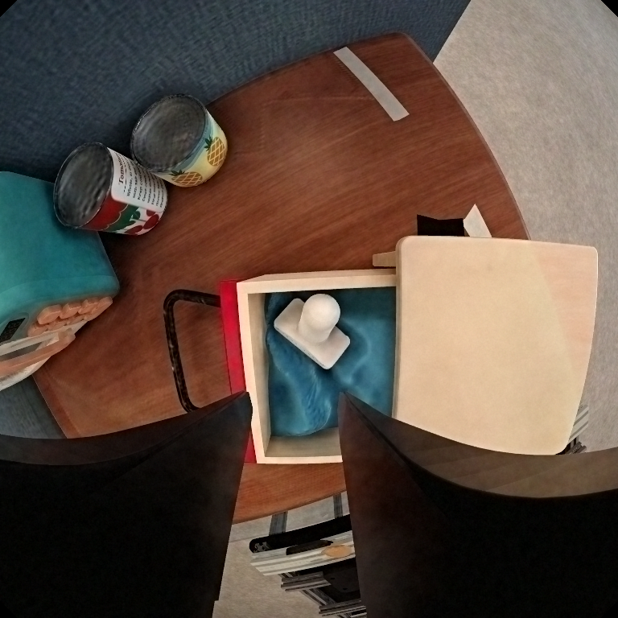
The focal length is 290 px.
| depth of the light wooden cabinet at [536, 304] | 128 mm. |
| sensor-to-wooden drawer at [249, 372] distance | 154 mm. |
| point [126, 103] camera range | 151 mm. |
